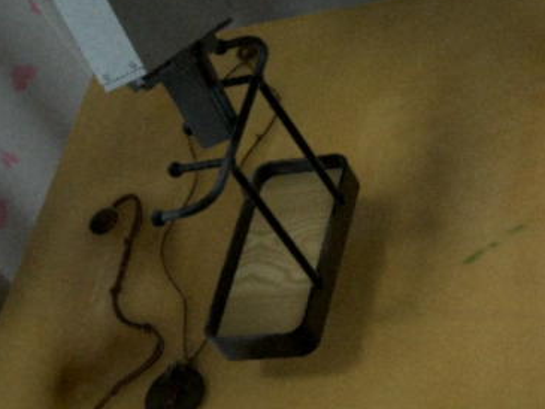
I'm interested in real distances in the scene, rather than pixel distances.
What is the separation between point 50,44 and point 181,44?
0.910 m

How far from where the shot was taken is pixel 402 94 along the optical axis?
1.472 meters

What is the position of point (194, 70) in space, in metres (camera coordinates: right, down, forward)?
(-0.060, -0.103, 1.167)

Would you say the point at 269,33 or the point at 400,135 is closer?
the point at 400,135

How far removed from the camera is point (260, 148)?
1513mm

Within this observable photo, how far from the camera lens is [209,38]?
1190mm

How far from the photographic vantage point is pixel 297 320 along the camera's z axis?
125.8 centimetres

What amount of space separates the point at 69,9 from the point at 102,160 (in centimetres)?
51.1

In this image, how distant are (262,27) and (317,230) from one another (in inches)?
15.53

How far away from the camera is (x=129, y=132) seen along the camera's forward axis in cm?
162.6

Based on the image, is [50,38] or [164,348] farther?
[50,38]

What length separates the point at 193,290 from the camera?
56.01 inches

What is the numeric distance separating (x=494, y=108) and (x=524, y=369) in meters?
0.305

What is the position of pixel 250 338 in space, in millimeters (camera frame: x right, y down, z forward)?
(-19, 111, 1245)

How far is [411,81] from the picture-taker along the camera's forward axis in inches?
58.21

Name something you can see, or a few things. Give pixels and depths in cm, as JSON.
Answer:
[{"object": "dark brown cord necklace", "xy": [102, 220], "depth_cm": 153.6}, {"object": "black jewelry stand", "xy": [279, 321], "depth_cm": 126.6}]

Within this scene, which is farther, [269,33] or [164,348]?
[269,33]

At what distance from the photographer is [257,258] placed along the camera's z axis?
1326 mm
